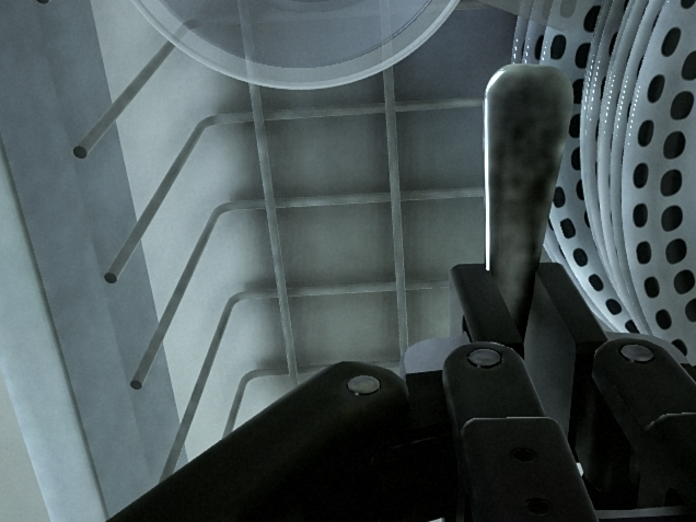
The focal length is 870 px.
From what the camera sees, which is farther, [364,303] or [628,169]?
[364,303]

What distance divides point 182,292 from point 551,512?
19.7 cm

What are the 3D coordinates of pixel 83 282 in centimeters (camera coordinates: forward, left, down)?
(19.9, 5.9, 0.5)

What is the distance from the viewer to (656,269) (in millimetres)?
245

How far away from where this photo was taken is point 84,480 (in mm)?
206

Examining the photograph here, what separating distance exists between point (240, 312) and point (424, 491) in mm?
231

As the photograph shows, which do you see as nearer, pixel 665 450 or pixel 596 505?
pixel 665 450

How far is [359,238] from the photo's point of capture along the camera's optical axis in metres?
0.33

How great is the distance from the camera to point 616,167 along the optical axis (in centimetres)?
23.4

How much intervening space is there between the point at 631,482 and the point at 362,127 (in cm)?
19.6

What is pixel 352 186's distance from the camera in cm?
31.6

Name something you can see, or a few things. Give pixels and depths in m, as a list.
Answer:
- steel spoon (532, 105): 0.149 m
- white wire dish rack (71, 217): 0.193 m

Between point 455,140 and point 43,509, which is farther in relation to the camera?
point 43,509

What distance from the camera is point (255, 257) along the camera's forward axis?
333mm

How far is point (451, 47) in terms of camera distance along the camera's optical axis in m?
0.29

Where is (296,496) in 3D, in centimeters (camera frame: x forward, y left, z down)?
(10.6, 0.6, 2.8)

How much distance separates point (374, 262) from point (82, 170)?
0.13 meters

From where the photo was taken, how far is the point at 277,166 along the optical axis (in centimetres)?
31.3
